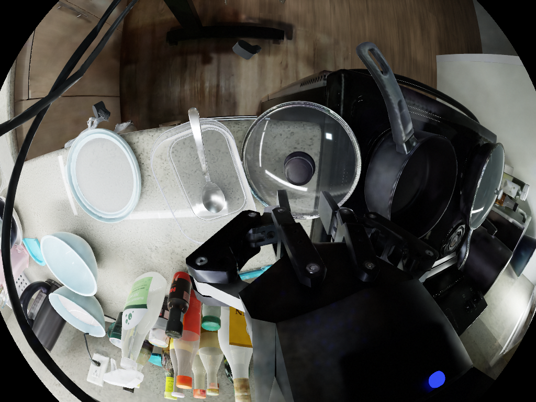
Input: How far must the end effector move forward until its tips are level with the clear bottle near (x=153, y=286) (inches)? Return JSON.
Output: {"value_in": 3.5}
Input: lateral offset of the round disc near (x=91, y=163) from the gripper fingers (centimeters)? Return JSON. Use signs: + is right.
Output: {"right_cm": -36.6}
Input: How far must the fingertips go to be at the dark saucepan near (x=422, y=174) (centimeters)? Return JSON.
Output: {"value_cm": 34.2}
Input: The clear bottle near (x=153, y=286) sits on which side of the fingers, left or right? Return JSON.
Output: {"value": "left"}
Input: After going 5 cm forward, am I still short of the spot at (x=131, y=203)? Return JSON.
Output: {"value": true}
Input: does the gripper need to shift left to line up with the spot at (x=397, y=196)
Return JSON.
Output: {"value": false}
